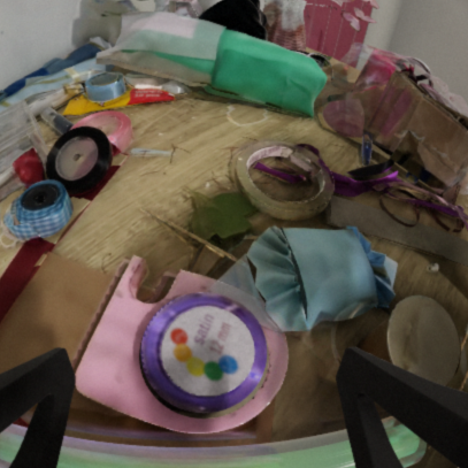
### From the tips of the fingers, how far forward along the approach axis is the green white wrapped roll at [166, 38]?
27.9 centimetres

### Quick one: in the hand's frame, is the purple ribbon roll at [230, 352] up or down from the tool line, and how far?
Down: 3.9 centimetres

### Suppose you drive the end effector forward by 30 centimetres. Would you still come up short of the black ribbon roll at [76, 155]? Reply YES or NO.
NO

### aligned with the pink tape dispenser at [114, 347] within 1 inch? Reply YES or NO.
NO

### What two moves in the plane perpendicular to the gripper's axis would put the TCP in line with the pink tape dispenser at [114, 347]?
Left: 5.4 centimetres, down: 5.0 centimetres

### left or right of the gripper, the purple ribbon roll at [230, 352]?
Right

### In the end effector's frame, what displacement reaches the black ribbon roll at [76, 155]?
Left: 12.7 centimetres, up: 5.5 centimetres, forward: 21.1 centimetres

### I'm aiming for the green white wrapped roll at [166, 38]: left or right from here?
Left

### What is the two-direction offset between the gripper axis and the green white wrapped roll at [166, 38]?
Left: 4.5 centimetres, up: 19.0 centimetres

